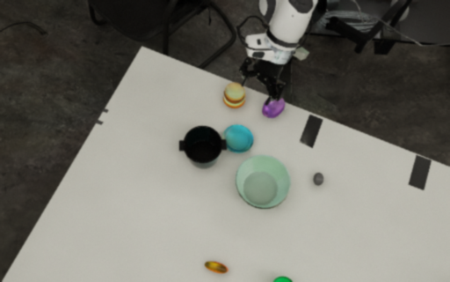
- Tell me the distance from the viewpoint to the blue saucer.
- 4.4 feet
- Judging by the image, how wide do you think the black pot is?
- 0.4 feet
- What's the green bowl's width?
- 0.5 feet
